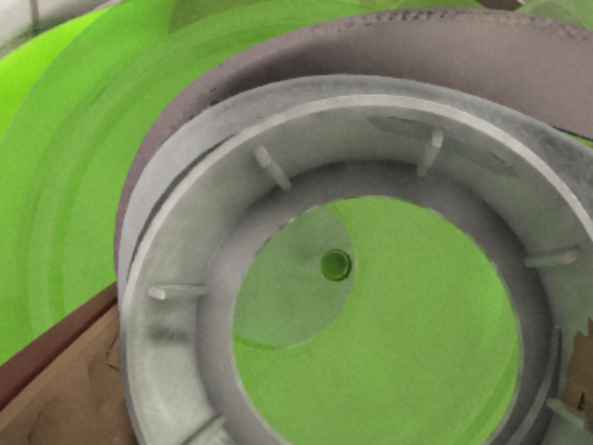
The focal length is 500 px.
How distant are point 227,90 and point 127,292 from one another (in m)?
0.028

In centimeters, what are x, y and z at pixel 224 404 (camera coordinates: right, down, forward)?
(-1.2, 2.8, 7.5)

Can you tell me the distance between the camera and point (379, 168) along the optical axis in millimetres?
76

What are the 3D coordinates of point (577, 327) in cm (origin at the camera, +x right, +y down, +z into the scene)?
(3.9, 1.4, 6.1)

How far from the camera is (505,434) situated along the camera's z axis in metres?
0.069

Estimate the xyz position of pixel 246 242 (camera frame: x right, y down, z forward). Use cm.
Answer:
(-0.8, 0.3, 7.7)

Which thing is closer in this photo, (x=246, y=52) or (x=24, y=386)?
(x=24, y=386)

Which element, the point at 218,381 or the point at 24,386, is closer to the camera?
the point at 24,386

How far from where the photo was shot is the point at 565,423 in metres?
0.061

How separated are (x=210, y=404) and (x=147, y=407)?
0.059 ft

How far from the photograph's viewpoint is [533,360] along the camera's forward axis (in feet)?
0.227

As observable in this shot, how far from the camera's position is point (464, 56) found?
0.059 metres

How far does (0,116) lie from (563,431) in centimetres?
20.5

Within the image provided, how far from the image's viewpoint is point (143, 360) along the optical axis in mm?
60

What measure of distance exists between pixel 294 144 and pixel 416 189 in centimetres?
2.1

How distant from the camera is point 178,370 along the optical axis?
70 mm

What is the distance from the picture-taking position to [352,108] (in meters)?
0.057

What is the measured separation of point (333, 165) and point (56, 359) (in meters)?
0.048

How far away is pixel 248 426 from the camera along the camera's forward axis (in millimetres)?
74

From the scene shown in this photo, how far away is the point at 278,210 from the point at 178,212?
0.021 m

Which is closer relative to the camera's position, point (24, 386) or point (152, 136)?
point (24, 386)
